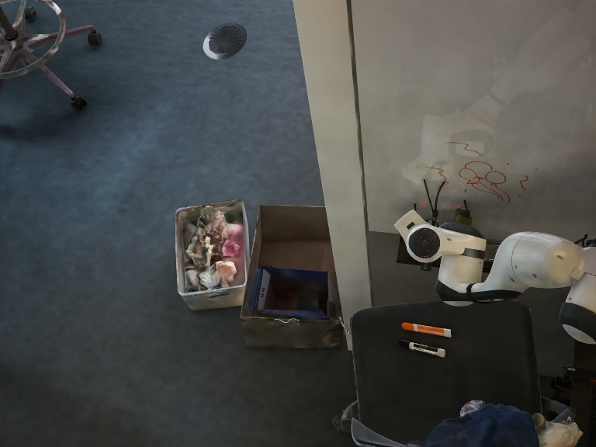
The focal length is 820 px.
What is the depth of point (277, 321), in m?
2.853
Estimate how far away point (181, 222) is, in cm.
327.3
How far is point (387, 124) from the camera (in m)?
1.795
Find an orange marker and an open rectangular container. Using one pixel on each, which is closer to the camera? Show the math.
Orange marker: pixel (421, 329), depth ≈ 221.9 cm
Open rectangular container: pixel (206, 276), depth ≈ 307.3 cm
Comparison: 221.9 < 307.3
Answer: orange marker
